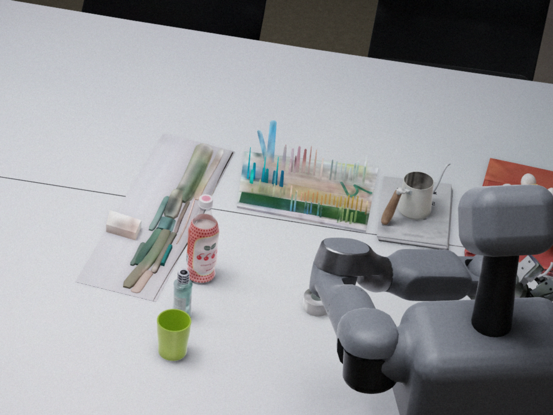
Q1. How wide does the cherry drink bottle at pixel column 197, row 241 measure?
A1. 0.07 m

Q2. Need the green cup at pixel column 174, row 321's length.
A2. 0.11 m

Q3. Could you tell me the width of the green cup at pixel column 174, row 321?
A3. 0.07 m

